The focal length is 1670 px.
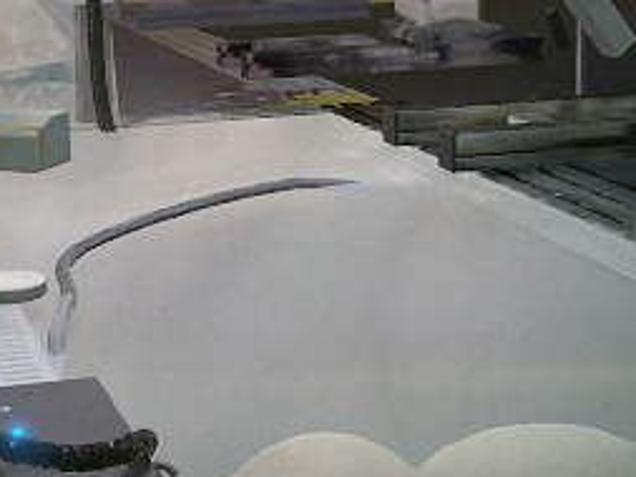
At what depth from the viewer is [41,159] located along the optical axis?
131.5 centimetres

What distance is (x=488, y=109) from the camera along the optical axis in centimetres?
141.2

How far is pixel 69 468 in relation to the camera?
0.582 metres

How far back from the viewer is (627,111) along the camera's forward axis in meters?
1.462

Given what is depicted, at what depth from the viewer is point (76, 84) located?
1561 mm

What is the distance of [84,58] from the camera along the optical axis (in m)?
1.534

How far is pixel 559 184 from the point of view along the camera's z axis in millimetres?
1242

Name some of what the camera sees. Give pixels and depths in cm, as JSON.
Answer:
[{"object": "white round lid", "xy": [18, 284], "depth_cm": 93.8}]

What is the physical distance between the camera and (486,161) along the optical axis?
1.290 m
